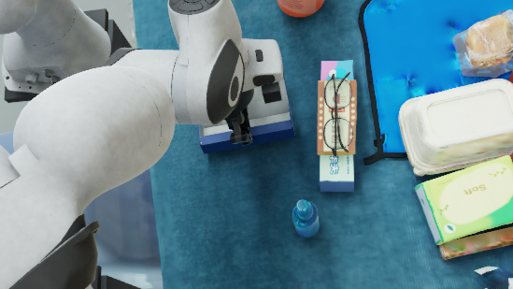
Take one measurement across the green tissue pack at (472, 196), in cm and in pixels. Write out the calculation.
Real size ≈ 9.5 cm
Edges: (463, 169), (483, 230)
Apparent size = √((483 - 463)² + (230 - 169)²) = 64 px
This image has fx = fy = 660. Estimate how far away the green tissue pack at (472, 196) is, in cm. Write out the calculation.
Distance from the camera = focal length × real size / apparent size = 660 × 9.5 / 64 = 98.0 cm
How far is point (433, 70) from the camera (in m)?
1.122
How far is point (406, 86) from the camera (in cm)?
112.5
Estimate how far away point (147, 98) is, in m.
0.597
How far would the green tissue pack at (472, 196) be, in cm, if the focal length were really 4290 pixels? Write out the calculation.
Distance from the camera = focal length × real size / apparent size = 4290 × 9.5 / 64 = 636.8 cm
